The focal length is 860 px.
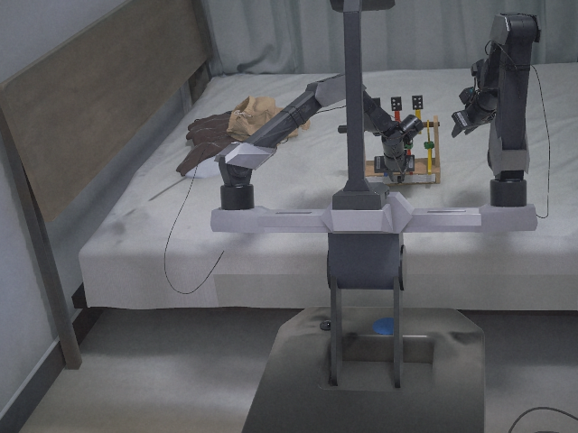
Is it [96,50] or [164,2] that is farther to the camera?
[164,2]

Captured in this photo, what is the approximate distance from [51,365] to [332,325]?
3.171ft

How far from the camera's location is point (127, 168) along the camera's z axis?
316.1 centimetres

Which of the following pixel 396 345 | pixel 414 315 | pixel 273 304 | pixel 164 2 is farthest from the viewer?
pixel 164 2

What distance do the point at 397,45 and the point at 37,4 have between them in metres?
1.568

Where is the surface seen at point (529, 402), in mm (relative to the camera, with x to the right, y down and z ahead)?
(634, 491, 2267)

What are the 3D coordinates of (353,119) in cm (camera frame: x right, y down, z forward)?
(14.5, -21.8, 192.8)

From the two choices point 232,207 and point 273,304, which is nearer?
point 232,207

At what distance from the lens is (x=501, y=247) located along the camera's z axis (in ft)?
7.279

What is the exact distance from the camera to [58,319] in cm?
256.5

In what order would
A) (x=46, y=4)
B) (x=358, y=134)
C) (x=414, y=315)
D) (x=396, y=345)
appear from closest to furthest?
(x=358, y=134) → (x=396, y=345) → (x=414, y=315) → (x=46, y=4)

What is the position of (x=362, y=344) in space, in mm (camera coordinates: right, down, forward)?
(186, 323, 2168)

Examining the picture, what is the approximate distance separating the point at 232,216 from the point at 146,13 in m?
1.297

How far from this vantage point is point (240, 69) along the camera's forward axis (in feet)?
12.135

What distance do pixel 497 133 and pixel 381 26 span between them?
1678 millimetres

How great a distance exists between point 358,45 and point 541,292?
0.844 meters

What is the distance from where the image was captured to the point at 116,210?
2.674 m

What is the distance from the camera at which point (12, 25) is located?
2413 mm

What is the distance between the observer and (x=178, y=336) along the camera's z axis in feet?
8.996

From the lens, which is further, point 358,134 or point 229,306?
point 229,306

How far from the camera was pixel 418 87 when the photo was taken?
333.3 cm

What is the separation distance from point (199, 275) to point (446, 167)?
0.830 meters

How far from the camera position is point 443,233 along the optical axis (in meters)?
2.289
